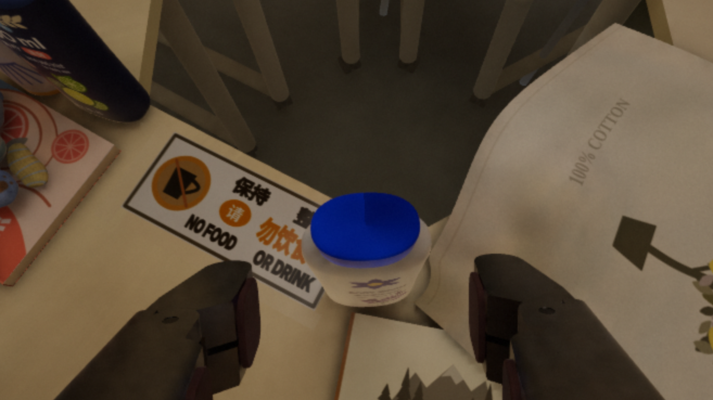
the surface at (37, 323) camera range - 0.420 m.
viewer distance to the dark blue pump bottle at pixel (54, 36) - 0.348 m.
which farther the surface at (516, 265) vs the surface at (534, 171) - The surface at (534, 171).
